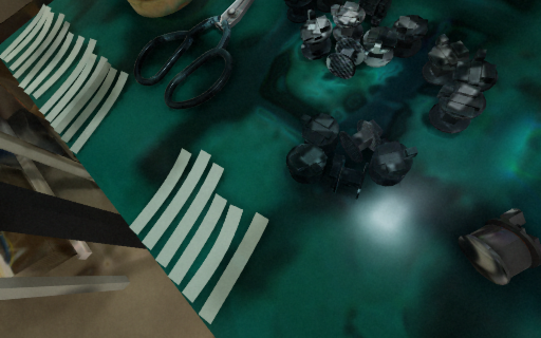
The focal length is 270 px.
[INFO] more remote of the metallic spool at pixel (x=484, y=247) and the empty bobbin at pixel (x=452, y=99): the empty bobbin
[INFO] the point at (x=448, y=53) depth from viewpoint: 214 mm
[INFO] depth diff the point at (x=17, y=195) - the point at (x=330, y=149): 198 mm
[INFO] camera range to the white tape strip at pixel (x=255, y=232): 211 mm
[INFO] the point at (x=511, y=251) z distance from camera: 153 mm
